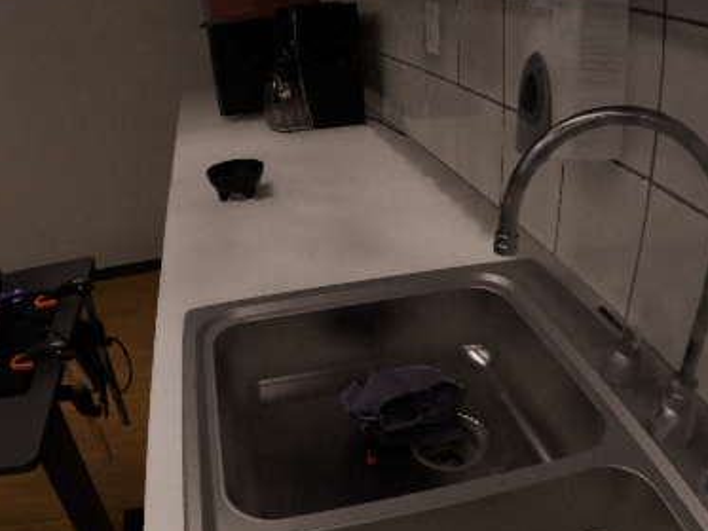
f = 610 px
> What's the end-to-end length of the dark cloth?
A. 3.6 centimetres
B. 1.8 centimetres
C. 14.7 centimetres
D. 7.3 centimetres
C. 14.7 centimetres
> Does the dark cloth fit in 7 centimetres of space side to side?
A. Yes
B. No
B. No
